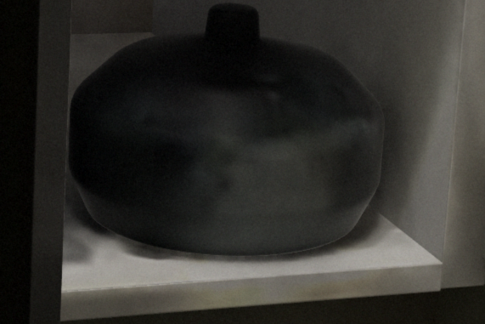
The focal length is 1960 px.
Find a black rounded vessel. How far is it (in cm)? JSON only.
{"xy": [227, 93], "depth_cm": 119.4}
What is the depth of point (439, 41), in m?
1.219
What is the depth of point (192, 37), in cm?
126.4
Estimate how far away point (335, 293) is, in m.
1.204
